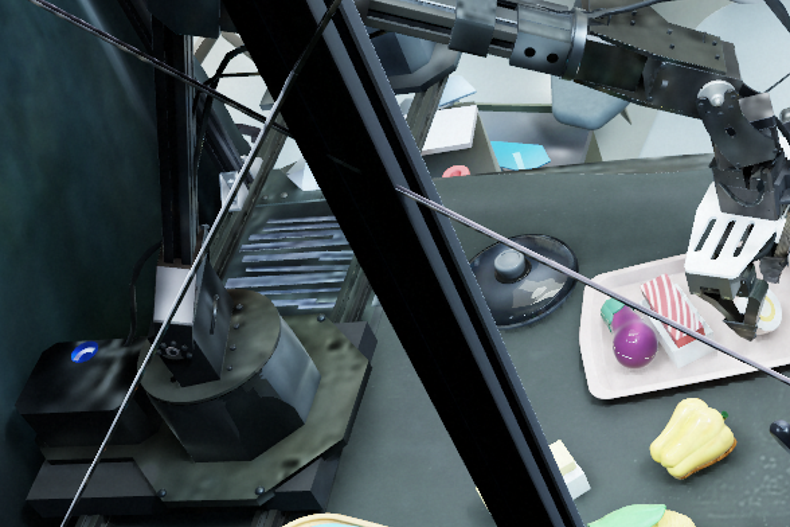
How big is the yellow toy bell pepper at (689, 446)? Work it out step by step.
Actual span: about 5.8 cm
Edge pixels: (671, 474), (714, 410)
Apparent span = sqrt((714 - 671)^2 + (474 - 410)^2) = 77 px
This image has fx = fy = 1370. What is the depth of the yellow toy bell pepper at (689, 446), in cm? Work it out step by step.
Distance = focal length * actual span / apparent span = 1370 * 5.8 / 77 = 103.2 cm
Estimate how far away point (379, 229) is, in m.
0.35
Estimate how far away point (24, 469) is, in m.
1.23
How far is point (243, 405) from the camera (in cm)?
108.3
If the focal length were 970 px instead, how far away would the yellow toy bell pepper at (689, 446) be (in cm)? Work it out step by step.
Distance = focal length * actual span / apparent span = 970 * 5.8 / 77 = 73.1 cm
